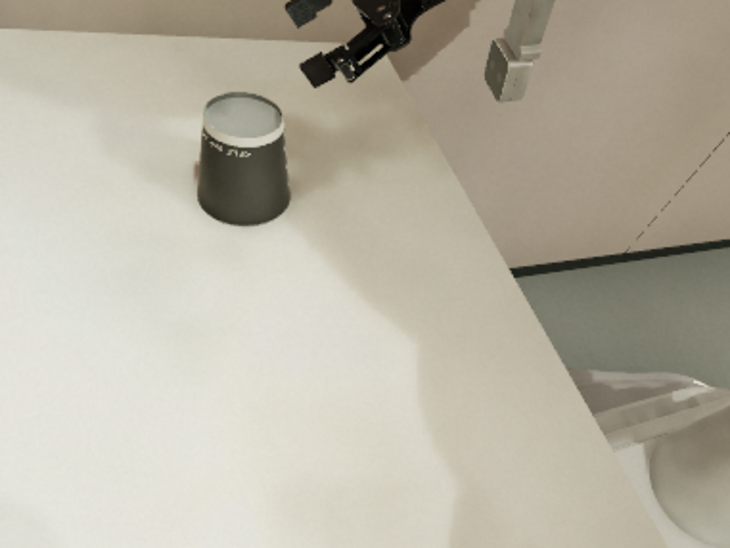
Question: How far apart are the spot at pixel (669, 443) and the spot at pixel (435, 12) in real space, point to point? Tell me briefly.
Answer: I'd say 0.749 metres.

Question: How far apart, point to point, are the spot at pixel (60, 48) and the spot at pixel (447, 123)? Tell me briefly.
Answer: Approximately 0.567 metres.

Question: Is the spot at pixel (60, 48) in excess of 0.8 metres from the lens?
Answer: No

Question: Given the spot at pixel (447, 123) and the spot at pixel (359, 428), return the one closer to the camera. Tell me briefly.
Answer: Should be the spot at pixel (359, 428).

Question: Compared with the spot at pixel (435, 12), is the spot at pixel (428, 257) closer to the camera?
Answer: Yes

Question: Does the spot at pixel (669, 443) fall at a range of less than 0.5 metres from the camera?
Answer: No

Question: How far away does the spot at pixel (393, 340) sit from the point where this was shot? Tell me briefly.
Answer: The camera is 0.412 metres from the spot at pixel (393, 340).

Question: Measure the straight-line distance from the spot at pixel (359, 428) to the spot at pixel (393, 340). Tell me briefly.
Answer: Looks like 0.079 metres.

